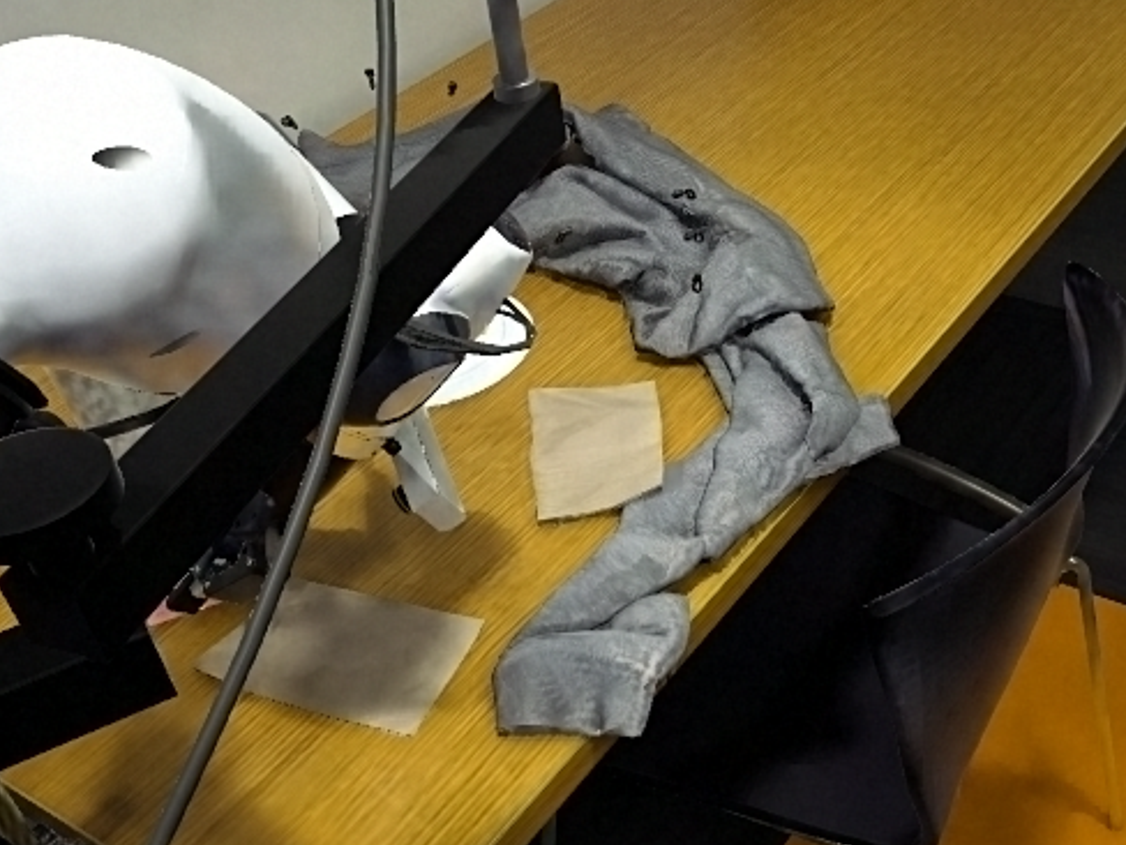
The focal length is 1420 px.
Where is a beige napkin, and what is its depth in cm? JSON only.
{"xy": [587, 437], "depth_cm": 109.5}
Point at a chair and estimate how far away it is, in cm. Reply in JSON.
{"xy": [815, 668], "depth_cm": 138.4}
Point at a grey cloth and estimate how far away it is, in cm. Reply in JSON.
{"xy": [774, 328], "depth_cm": 109.6}
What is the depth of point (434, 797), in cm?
84.4
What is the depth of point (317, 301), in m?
0.40
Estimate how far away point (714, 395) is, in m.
1.12
